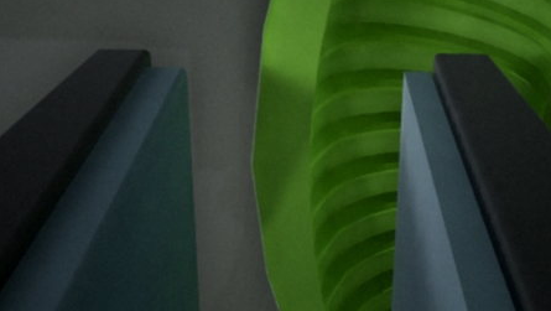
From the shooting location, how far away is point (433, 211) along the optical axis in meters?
0.046

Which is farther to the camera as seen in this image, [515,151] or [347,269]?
[347,269]

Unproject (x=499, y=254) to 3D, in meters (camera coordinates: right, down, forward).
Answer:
(0.011, 0.005, 0.040)

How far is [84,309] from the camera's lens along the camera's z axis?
0.125 feet

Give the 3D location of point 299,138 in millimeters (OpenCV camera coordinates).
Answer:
(2, -1, 73)

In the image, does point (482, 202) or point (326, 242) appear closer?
point (482, 202)

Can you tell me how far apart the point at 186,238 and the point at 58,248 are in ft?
0.087

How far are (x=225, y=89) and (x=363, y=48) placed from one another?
0.017m

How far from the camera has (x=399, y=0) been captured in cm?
7.7

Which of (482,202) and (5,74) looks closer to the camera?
(482,202)

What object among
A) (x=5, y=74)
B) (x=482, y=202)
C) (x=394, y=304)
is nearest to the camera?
(x=482, y=202)

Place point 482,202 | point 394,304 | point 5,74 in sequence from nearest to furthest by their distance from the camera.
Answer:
point 482,202, point 394,304, point 5,74

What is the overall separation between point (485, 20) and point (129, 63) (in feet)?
0.111

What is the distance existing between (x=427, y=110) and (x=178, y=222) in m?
0.020

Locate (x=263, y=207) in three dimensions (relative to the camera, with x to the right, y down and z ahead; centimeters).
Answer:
(-0.1, 0.5, 7.6)

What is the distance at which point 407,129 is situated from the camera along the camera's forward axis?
60 millimetres

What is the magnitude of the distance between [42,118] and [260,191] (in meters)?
0.027

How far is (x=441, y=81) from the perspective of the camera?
0.061 meters

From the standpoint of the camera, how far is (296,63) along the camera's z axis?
2.76 inches

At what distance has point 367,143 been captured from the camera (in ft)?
0.272

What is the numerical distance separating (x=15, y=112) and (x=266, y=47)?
0.035 m

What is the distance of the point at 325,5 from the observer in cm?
6.8

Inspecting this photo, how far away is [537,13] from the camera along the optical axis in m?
0.073
